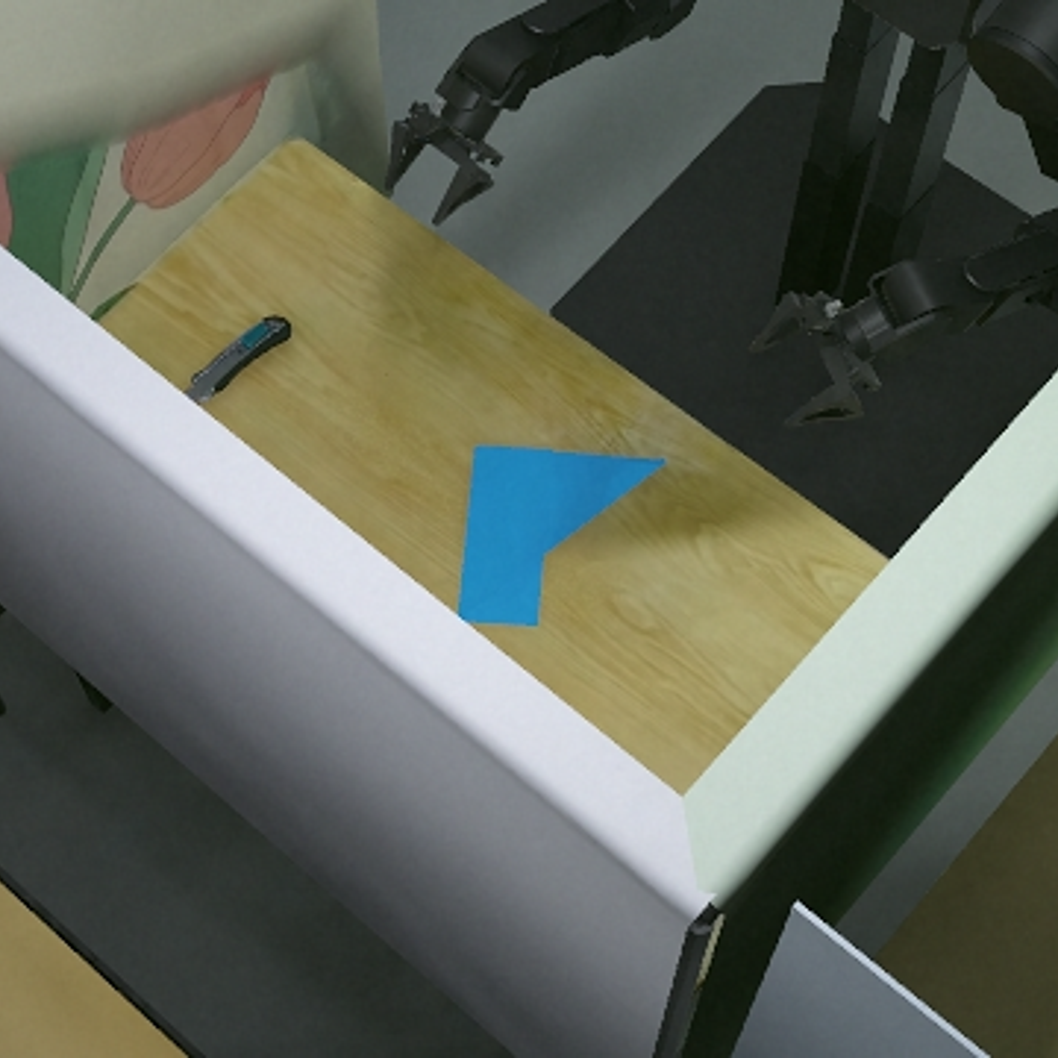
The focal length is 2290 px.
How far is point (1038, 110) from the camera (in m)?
2.229
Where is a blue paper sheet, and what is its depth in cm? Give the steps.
Location: (562, 506)
Edges: (492, 447), (563, 540)
Size in the image = √((563 - 492)² + (540 - 447)²) = 117 px
True size ≈ 13.2 cm
Distance = focal length × true size / size in the image = 2290 × 13.2 / 117 = 258.4 cm
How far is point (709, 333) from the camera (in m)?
3.114
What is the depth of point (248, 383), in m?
2.532
